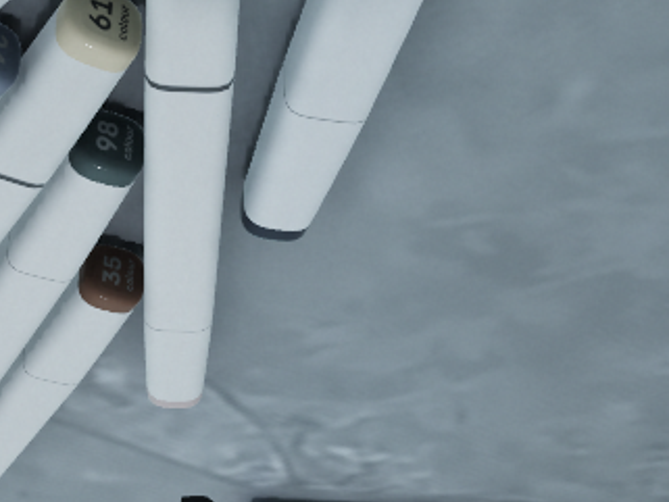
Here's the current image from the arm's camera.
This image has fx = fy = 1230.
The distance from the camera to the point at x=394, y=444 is 34 cm.
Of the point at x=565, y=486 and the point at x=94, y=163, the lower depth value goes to the point at x=94, y=163.
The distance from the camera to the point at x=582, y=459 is 35 cm.
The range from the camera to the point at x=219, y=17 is 18 cm.
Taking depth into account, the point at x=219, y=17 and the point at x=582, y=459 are 21 cm apart.
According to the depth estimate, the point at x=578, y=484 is 36 cm from the camera.
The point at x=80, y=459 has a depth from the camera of 34 cm.
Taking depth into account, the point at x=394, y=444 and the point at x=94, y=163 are 16 cm apart.
